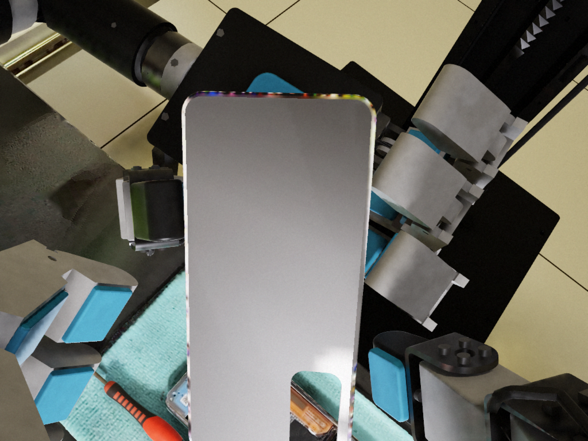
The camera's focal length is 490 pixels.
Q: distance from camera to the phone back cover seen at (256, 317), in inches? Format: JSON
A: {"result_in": 7.8}
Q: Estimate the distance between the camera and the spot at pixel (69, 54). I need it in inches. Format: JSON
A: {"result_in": 29.0}
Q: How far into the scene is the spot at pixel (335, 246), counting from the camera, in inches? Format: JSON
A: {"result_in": 7.3}
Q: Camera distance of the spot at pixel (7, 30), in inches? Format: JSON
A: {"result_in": 12.5}
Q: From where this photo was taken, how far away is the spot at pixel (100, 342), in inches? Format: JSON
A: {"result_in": 14.0}
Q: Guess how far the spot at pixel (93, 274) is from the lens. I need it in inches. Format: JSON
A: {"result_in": 6.6}
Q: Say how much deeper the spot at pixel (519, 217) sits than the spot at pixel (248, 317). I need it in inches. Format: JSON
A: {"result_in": 28.3}
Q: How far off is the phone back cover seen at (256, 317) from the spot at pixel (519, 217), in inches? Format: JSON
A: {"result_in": 33.2}
